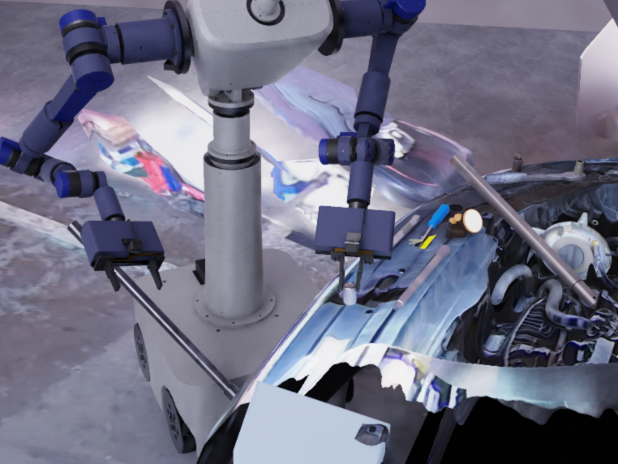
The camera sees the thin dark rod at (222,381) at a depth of 2.14 meters.
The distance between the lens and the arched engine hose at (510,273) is 1.84 meters.
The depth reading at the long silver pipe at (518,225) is 1.91 meters.
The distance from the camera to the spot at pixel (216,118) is 2.15 meters.
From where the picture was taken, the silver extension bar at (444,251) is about 1.74 meters away.
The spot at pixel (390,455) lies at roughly 1.33 meters from the camera.
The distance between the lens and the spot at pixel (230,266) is 2.33 meters.
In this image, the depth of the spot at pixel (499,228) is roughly 1.97 meters.
